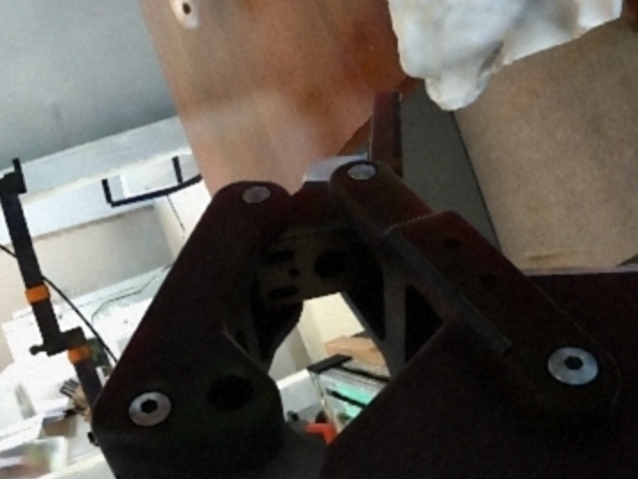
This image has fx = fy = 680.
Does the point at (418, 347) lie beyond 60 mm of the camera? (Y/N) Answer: Y
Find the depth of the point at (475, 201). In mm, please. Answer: Roughly 1642 mm
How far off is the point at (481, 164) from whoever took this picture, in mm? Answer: Roughly 1586 mm
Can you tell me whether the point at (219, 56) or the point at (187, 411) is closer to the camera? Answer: The point at (187, 411)
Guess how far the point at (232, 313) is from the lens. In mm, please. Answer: Roughly 97 mm
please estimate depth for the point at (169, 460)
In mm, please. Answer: Roughly 77 mm
